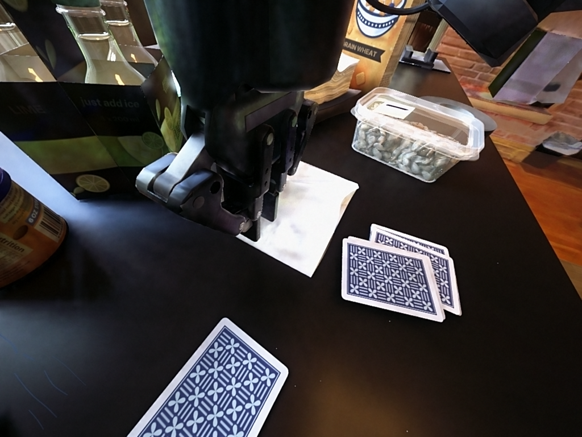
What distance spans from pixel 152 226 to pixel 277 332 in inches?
6.39

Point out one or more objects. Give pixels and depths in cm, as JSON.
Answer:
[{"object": "blue playing cards", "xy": [361, 272], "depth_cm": 18.1}, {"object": "playing card", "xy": [441, 276], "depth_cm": 19.4}, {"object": "green capped bottle", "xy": [100, 61], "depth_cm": 14.3}]

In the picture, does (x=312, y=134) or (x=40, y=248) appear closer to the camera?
(x=40, y=248)

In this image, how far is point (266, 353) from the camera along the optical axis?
14.2 cm

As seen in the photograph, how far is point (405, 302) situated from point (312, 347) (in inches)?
3.52

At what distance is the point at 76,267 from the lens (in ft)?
0.542

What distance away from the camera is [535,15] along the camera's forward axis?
0.089 ft

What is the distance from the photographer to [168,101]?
0.651ft

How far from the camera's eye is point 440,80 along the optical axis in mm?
725

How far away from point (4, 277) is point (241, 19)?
24.3cm

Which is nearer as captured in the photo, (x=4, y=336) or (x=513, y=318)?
(x=4, y=336)

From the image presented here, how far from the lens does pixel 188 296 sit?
162 mm

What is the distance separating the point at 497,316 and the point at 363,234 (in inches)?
5.55

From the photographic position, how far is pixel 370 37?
14.48 inches

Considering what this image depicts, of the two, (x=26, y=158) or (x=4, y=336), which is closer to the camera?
(x=4, y=336)

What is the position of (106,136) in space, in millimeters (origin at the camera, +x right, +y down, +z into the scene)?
(-165, -74, 172)

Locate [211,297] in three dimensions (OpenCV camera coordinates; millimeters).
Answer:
(-68, 67, 163)

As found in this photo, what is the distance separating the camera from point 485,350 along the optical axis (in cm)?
16.3
